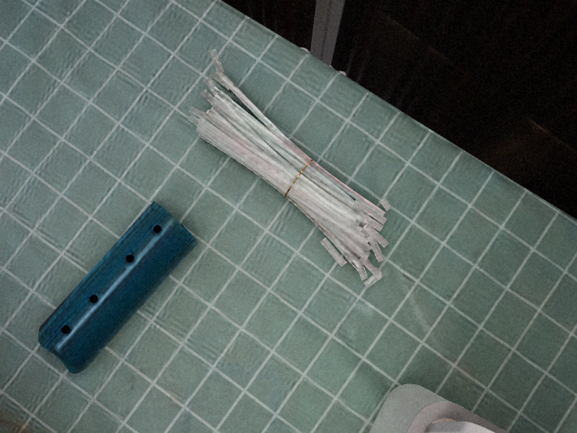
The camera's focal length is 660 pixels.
Planning a pinch grasp on the dark teal block: how wide is it?
(A) 3 centimeters (B) 2 centimeters (C) 6 centimeters
(C)
What is the real-world size of the dark teal block at its longest?
(A) 8 centimeters (B) 17 centimeters (C) 4 centimeters (D) 36 centimeters
(B)
Range to the dark teal block?
(A) 45 centimeters (B) 63 centimeters (C) 32 centimeters (D) 89 centimeters
(B)
